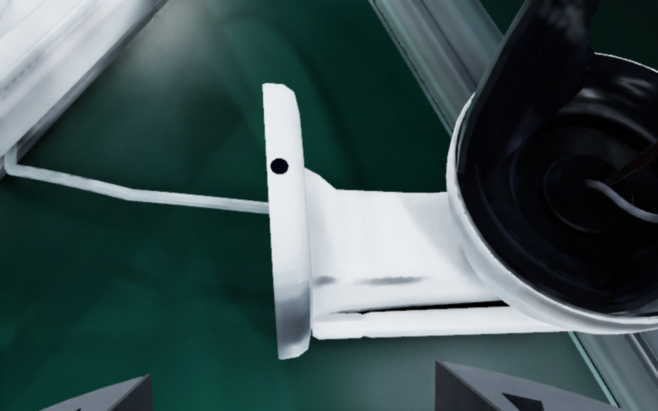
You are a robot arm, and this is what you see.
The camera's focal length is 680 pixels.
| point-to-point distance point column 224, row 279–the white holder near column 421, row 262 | 0.08 metres |
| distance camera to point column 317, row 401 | 0.23 metres |
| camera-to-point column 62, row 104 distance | 0.27 metres |
